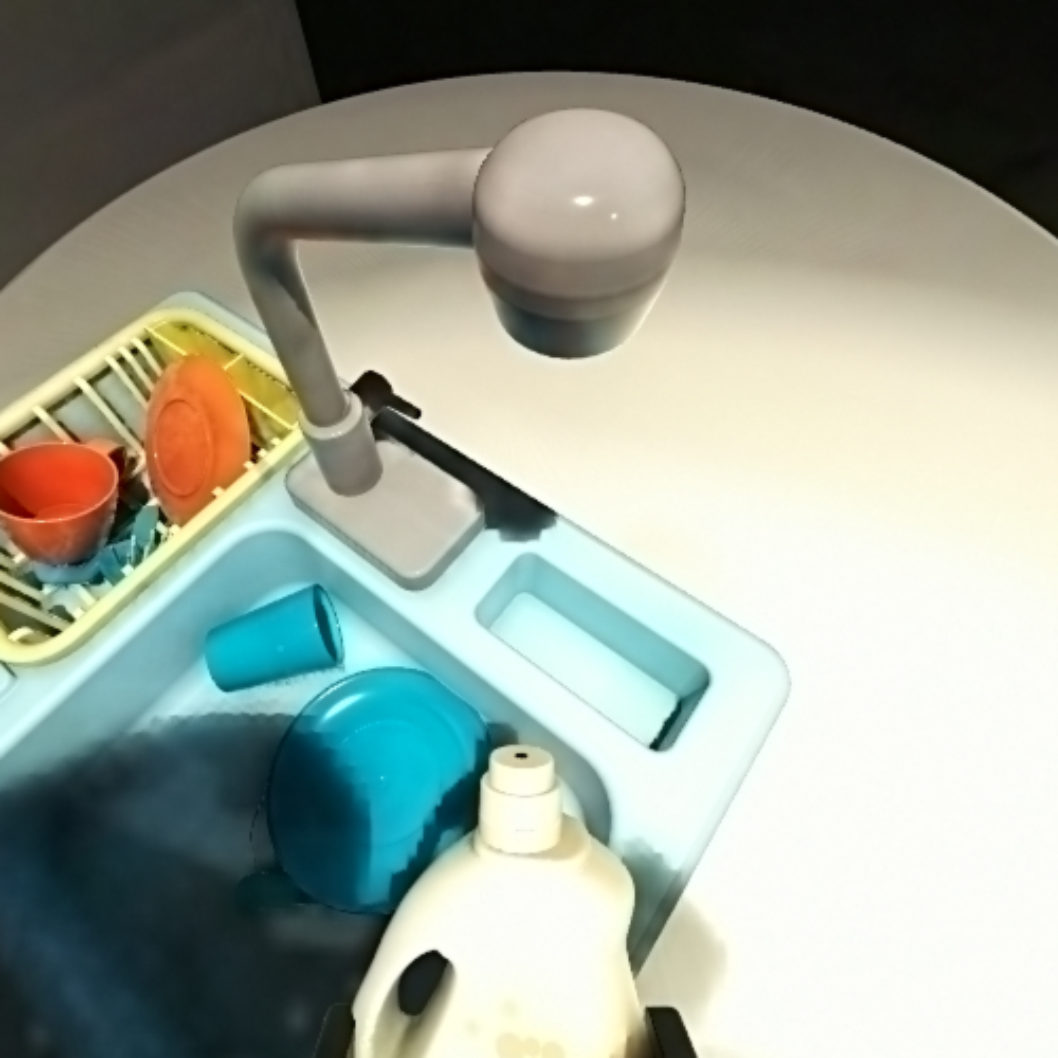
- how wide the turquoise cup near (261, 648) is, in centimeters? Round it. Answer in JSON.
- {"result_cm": 4}
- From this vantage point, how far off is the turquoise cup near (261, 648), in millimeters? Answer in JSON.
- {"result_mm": 290}
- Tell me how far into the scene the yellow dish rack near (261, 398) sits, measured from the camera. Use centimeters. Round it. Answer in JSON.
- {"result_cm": 38}
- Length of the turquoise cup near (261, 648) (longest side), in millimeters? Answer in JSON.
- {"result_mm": 63}
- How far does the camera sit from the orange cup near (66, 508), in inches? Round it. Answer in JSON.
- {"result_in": 14}
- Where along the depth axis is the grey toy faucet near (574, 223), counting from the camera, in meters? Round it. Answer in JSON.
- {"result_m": 0.09}
